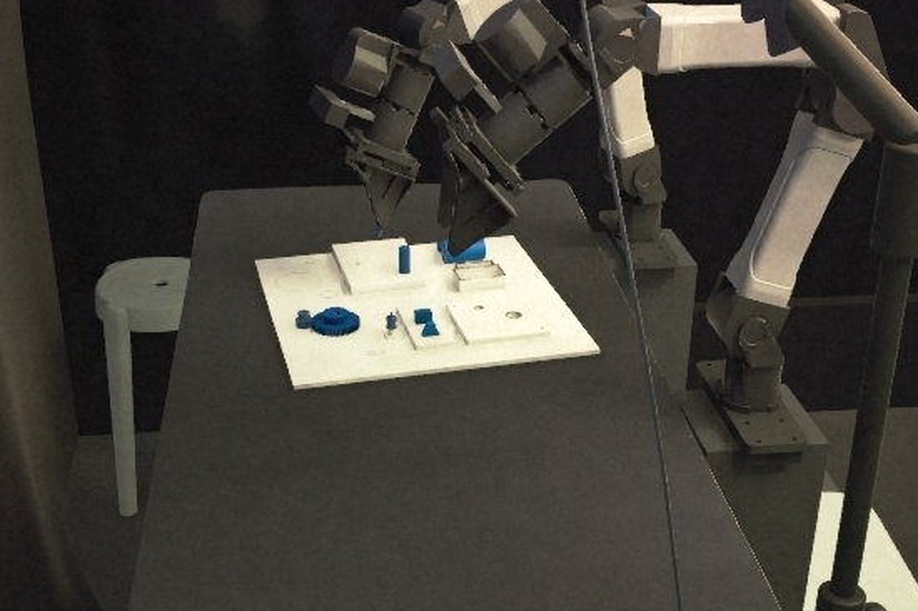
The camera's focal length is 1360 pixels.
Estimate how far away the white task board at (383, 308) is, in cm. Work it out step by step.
Actual span ≈ 38.4 cm
Opposite edges: (272, 322), (553, 288)
Span in the image = √((553 − 272)² + (322 − 288)²) = 283 px
Distance from the camera = focal length × actual span ÷ span in the image = 1360 × 38.4 ÷ 283 = 184.5 cm
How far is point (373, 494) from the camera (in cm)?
140.9
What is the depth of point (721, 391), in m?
1.546
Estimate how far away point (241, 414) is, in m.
1.556
